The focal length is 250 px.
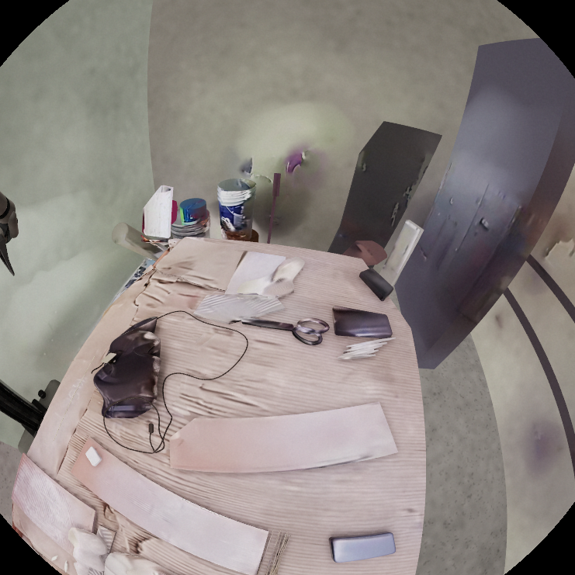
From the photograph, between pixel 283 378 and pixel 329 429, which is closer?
pixel 329 429

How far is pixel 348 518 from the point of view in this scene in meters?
0.327

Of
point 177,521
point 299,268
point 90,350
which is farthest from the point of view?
point 299,268

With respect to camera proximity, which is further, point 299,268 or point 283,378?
point 299,268

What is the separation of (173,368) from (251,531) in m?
0.419

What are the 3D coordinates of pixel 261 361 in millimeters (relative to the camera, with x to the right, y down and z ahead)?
(-63, 183, 589)

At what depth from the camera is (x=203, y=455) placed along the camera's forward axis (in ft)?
1.308

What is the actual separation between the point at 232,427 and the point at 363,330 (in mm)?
423

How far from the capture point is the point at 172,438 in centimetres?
41.4

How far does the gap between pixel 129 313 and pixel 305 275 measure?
1.983 ft

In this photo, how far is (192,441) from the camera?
416mm

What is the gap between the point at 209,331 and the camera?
64.5cm

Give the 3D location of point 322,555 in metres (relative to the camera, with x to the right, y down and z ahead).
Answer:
(0.070, 0.506, 0.269)

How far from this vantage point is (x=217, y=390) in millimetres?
522

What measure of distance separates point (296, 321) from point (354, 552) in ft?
1.957

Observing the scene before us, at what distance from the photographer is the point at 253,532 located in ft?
0.968

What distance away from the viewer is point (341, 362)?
1.989 feet
